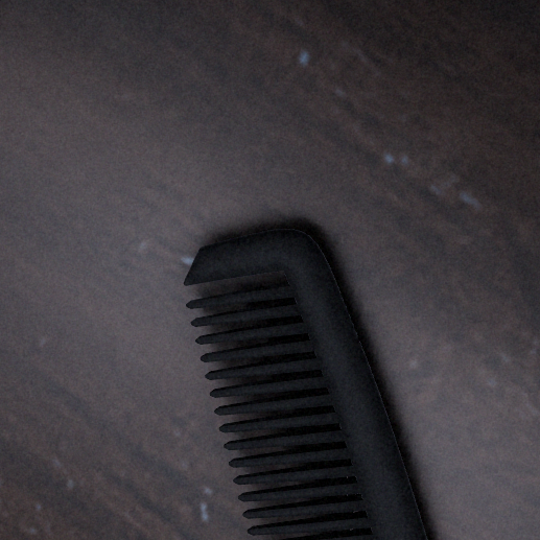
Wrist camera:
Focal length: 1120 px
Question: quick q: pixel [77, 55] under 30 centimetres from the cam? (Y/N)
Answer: Y

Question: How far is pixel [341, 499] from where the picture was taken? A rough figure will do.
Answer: 17 centimetres

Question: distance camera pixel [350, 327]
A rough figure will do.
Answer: 16 centimetres

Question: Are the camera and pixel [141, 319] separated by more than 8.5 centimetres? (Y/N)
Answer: Y

